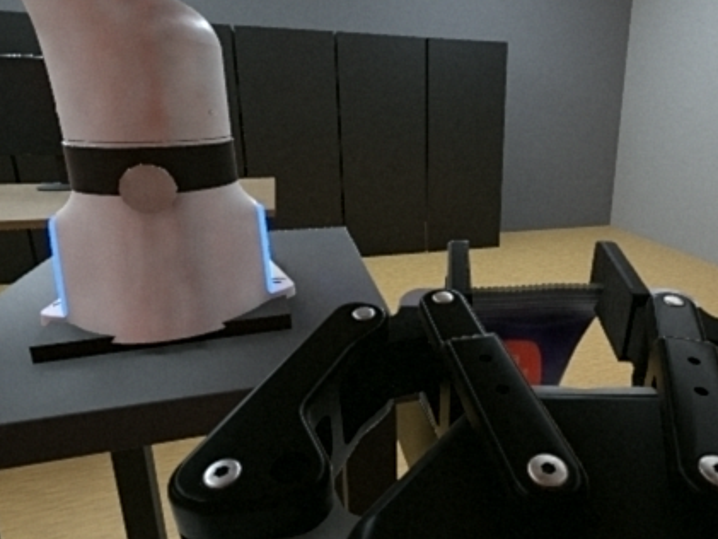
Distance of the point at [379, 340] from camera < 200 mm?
Yes
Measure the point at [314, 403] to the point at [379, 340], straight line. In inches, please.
The direct distance between the point at [314, 403] and the point at [379, 340] works out to 0.9 in.
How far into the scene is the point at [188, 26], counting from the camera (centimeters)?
The depth of the point at [188, 26] is 38.6 cm.
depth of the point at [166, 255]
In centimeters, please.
The camera is separated from the point at [166, 255] by 41.0 cm.
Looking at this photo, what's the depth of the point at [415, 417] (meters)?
Along the camera's viewing axis, the point at [415, 417] is 0.428 m out.
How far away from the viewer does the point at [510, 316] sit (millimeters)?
The camera is separated from the point at [510, 316] by 163 mm.
